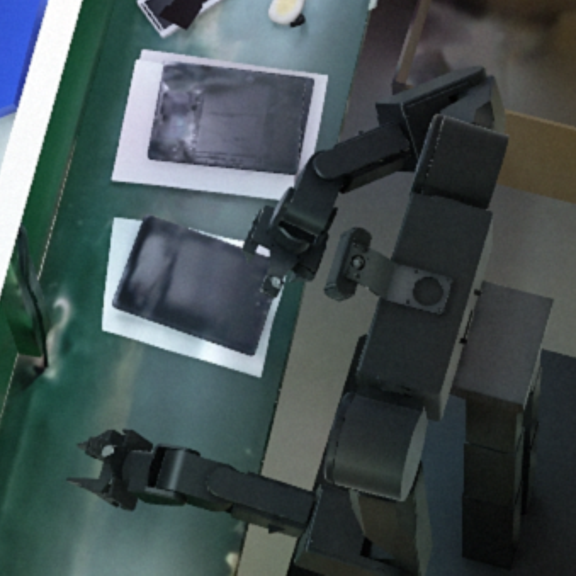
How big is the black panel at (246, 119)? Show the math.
Real span ≈ 22.5 cm
Edges: (154, 109), (302, 125)
Span in pixels = √((302 - 154)² + (125 - 109)²) = 149 px
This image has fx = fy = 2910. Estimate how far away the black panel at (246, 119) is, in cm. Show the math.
Distance from the camera = focal length · real span / span in pixels = 2910 · 22.5 / 149 = 439.4 cm
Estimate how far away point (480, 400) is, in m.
3.84
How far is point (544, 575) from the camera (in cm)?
462.4
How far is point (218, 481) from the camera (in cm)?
399.8
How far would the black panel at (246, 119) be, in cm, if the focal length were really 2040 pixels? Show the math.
Distance from the camera = focal length · real span / span in pixels = 2040 · 22.5 / 149 = 308.1 cm
